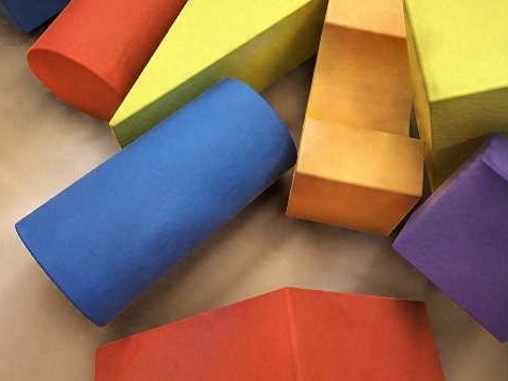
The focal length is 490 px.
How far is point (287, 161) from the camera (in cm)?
15.6
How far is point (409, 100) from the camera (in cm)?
17.5
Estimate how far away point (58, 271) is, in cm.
12.0
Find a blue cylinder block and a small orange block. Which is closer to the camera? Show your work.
Blue cylinder block: at (178, 182), depth ~ 13.5 cm
Small orange block: at (360, 87), depth ~ 17.5 cm
Depths: 13.5 < 17.5
Closer: blue cylinder block
